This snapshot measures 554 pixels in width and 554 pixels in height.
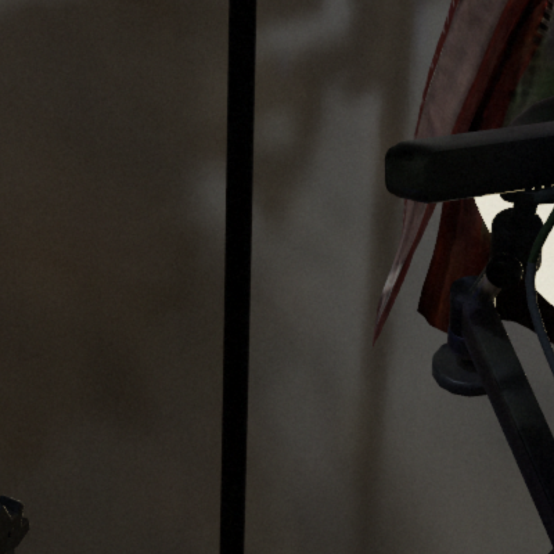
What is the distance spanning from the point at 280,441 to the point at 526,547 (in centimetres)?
22.1

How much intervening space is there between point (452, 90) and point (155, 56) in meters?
0.553

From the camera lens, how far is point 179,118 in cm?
291.1

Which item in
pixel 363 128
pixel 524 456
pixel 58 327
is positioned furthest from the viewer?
pixel 58 327

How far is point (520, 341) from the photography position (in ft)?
9.432

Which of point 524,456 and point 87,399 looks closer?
point 524,456

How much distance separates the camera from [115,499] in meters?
3.193

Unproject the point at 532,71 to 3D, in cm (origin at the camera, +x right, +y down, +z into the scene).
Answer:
(15.8, -12.7, 233.1)

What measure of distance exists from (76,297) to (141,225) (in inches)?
4.50

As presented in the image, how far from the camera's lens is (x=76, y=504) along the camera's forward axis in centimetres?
322.1

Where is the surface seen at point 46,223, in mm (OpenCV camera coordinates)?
(-186, -43, 3045)

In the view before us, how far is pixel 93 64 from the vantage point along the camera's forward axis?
9.584ft

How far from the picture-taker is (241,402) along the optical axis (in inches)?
109.70

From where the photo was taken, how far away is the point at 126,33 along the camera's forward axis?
9.471 ft

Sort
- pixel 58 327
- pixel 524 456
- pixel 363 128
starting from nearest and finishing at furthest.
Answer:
pixel 524 456 → pixel 363 128 → pixel 58 327

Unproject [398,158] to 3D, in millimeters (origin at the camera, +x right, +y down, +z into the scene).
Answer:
(63, -61, 1962)

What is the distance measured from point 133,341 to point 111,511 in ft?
0.647

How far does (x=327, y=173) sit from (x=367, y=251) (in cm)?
7.1

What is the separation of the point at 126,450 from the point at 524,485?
0.373 meters

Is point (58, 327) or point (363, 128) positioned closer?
point (363, 128)

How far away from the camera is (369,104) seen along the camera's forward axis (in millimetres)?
2812

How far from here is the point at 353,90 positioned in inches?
110.68

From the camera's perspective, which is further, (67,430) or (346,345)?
(67,430)
